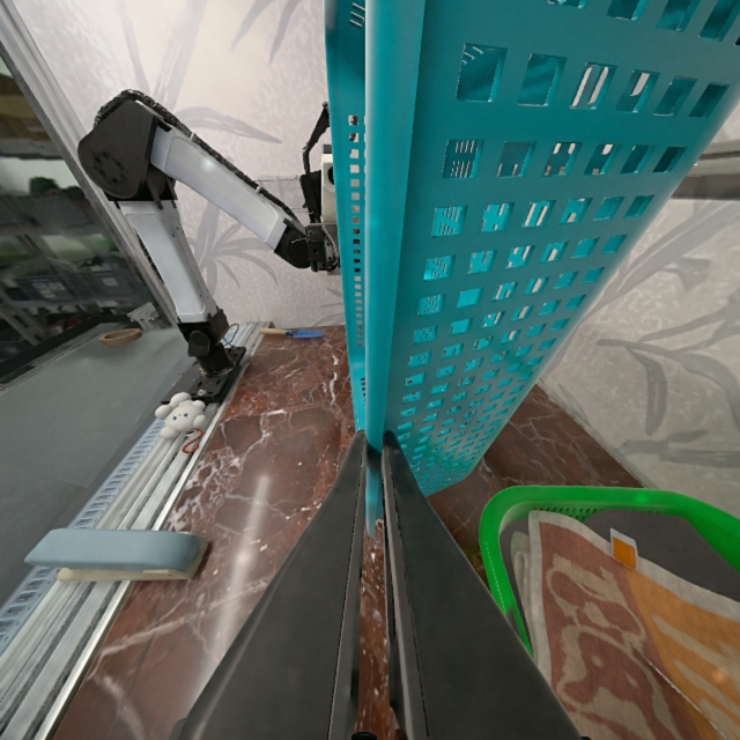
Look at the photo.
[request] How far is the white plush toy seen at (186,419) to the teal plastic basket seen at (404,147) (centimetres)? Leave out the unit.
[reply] 54.6
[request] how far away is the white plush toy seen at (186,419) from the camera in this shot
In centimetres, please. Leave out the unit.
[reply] 43.3
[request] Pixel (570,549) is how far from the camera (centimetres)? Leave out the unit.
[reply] 20.6
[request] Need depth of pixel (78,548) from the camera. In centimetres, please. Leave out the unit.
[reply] 24.7
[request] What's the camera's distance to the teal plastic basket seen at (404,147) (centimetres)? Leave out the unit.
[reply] 3.2
